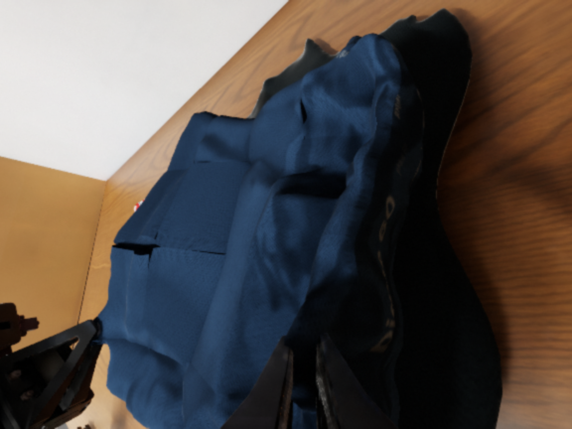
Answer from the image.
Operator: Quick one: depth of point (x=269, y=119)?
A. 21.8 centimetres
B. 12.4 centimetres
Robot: A.
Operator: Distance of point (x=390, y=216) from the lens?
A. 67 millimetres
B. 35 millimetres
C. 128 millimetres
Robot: C.
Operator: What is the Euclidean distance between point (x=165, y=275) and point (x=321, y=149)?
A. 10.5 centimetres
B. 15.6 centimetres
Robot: B.
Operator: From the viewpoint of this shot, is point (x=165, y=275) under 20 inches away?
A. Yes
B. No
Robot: A.
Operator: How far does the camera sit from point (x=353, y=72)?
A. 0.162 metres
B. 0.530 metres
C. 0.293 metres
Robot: A.
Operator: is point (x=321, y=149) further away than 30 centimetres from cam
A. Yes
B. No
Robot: B.
